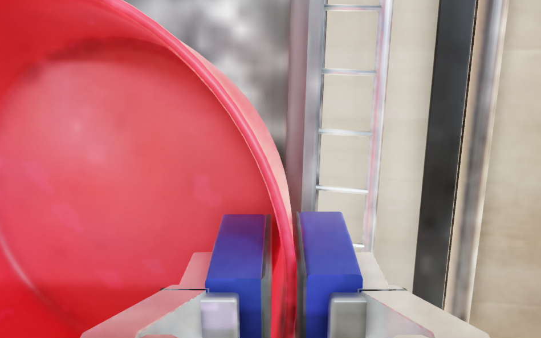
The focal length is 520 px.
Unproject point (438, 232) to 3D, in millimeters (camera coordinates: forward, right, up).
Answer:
(232, 76, -29)

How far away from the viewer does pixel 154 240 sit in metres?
0.15

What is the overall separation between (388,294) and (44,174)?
0.11m

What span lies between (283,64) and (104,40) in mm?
49

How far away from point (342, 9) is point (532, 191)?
174 mm

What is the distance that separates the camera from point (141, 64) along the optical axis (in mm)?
140

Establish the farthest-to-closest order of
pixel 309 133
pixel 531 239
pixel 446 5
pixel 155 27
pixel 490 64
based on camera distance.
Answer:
pixel 531 239, pixel 490 64, pixel 446 5, pixel 309 133, pixel 155 27

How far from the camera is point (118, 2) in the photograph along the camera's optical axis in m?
0.09

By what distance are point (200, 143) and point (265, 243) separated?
47 mm

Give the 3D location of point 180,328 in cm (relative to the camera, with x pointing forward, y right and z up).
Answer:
(8.1, -1.4, -2.5)

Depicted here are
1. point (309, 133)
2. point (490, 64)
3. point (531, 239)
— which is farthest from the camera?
point (531, 239)

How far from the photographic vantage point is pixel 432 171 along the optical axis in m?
0.23

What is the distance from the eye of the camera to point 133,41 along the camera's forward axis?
0.14m

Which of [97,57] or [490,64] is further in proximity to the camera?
[490,64]

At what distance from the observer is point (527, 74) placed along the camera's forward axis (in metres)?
0.25

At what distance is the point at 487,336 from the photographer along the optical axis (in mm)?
71

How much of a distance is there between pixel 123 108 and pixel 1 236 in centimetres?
6.1

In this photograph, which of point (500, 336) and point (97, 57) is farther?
point (500, 336)

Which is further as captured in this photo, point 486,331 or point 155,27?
point 486,331

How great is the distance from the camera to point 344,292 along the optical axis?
87mm

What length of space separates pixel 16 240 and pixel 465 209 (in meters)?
0.20

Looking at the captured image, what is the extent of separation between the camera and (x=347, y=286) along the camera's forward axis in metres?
0.09

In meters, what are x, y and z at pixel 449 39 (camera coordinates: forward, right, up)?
(0.212, 0.074, 0.053)
